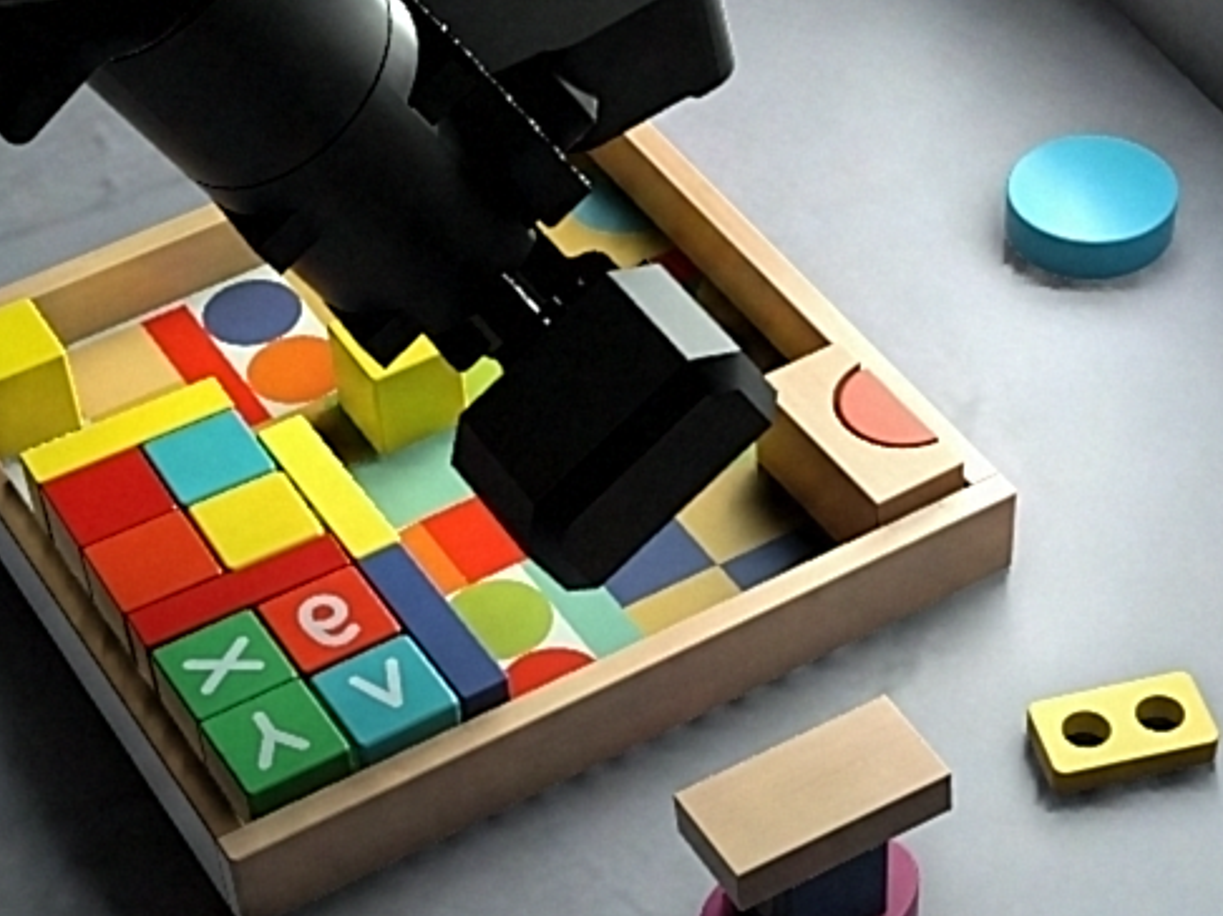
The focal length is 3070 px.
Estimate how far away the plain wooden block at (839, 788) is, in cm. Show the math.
Physical size ≈ 6.1 cm
Edge pixels: (697, 857), (928, 746)
Apparent size = √((928 - 697)² + (857 - 746)²) = 256 px
Depth = focal length × physical size / apparent size = 3070 × 6.1 / 256 = 73.2 cm
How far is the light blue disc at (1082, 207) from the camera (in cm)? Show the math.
Physical size ≈ 5.1 cm
Edge pixels: (1004, 207), (1177, 207)
Apparent size = 1177 - 1004 = 173 px
Depth = focal length × physical size / apparent size = 3070 × 5.1 / 173 = 90.5 cm
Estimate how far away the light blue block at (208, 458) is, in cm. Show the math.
Physical size ≈ 2.9 cm
Edge pixels: (161, 485), (252, 435)
Apparent size = √((252 - 161)² + (485 - 435)²) = 104 px
Depth = focal length × physical size / apparent size = 3070 × 2.9 / 104 = 85.6 cm
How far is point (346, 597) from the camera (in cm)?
79.9
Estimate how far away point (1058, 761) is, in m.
0.783
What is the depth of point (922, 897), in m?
0.769
